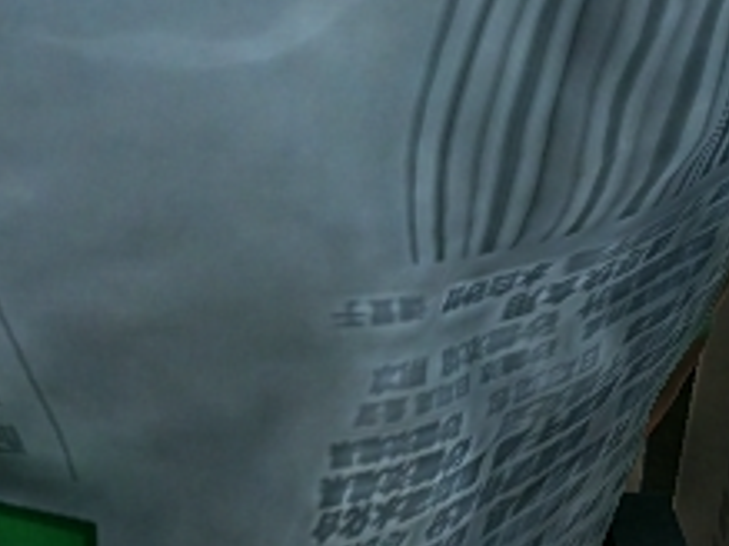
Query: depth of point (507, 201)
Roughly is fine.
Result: The depth is 8 cm.
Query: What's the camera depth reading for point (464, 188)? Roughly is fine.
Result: Its depth is about 8 cm.
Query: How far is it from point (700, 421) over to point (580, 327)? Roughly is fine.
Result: About 10 cm, straight-line.
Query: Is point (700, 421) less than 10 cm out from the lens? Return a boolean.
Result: False
